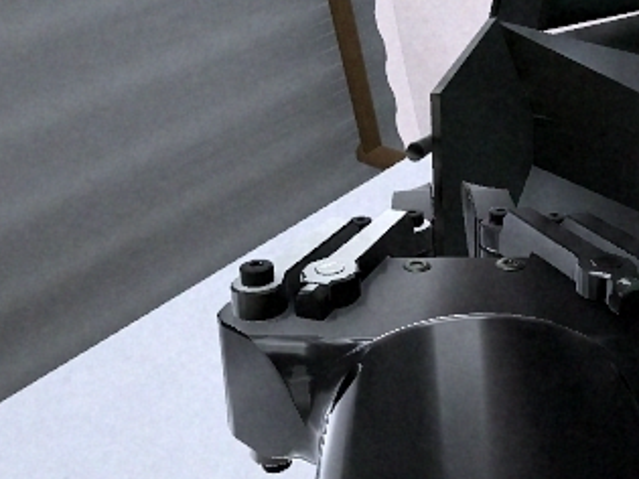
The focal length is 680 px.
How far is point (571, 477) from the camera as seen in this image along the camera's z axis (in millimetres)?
65

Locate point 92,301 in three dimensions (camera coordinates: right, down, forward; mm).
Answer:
(-491, 131, 1641)

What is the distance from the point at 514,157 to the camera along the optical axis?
0.263 m

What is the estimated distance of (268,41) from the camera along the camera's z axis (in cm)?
165.9

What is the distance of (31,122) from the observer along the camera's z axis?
4.668 ft

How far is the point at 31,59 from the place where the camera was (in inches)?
54.77

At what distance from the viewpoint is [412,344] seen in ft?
0.308

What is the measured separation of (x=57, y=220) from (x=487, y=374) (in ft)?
5.069

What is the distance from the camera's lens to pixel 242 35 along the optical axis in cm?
161.4

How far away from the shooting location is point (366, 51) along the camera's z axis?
1.838 meters

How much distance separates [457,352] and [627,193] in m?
0.203

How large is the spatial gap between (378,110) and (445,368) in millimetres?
1893

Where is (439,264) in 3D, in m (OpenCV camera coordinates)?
(0.026, 0.005, 0.143)

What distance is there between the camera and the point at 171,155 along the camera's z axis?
1613 millimetres

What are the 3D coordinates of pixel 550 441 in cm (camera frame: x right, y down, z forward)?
(2.4, 2.1, 6.9)
